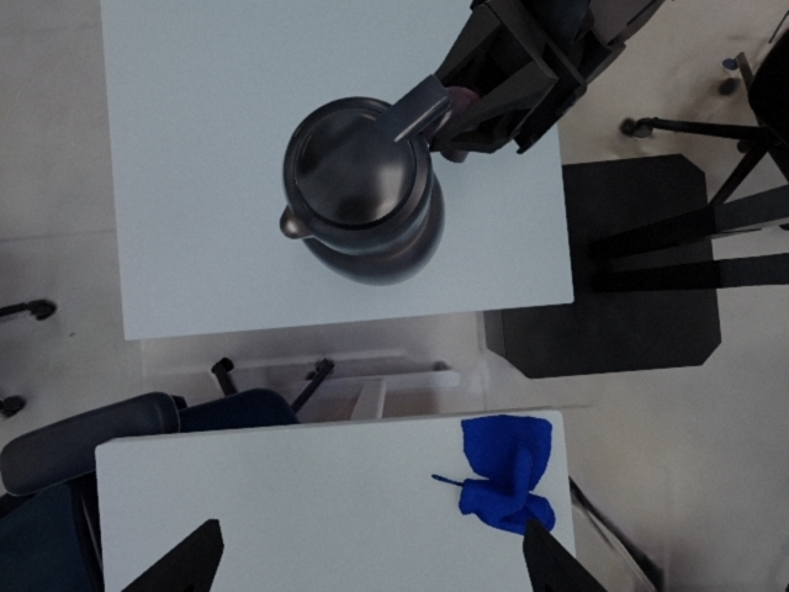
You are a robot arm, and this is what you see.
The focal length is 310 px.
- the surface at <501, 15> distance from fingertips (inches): 11.3
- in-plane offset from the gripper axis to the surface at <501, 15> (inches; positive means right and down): (3.0, -8.7)
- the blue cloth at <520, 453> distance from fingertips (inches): 12.0
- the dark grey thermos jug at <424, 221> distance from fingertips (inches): 7.5
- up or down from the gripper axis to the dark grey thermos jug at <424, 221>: up
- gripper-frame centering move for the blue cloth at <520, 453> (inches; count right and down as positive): (5.9, 6.5)
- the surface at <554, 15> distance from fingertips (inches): 11.6
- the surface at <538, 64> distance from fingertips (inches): 10.4
